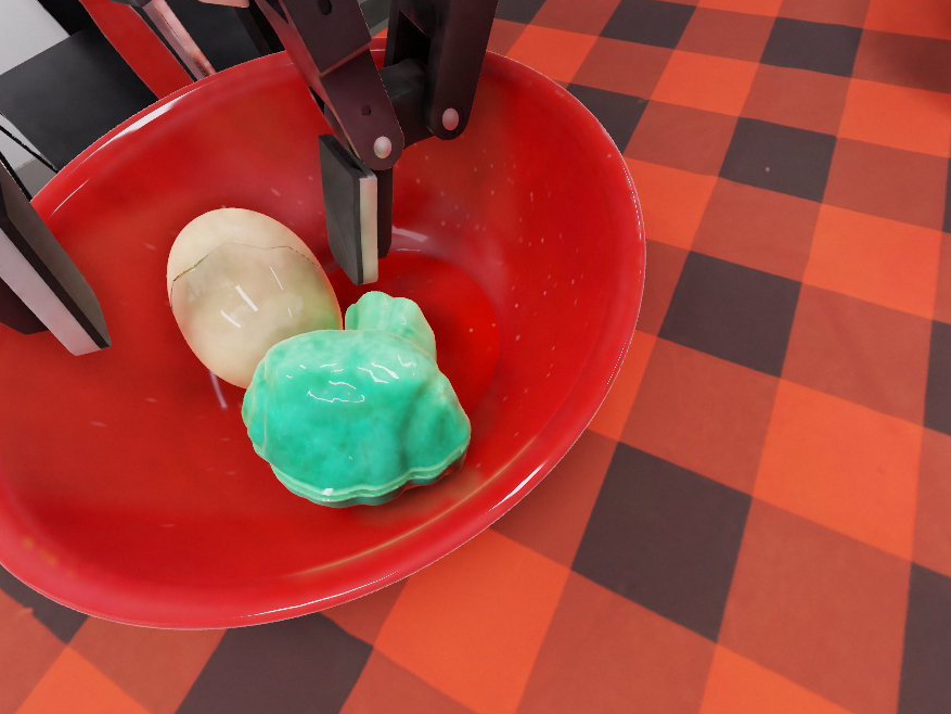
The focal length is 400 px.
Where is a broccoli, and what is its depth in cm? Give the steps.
Position in the image: (334, 425)
Endpoints: (265, 458), (435, 361)
Size in the image = sqrt((435 - 265)^2 + (458 - 361)^2) = 196 px
True size: about 4.5 cm
Distance from the camera = focal length * true size / size in the image = 400 * 4.5 / 196 = 9.2 cm
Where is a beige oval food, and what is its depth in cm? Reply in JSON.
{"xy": [232, 226], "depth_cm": 11.7}
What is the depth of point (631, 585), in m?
0.11
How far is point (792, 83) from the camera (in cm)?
18.6
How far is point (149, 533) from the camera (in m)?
0.09
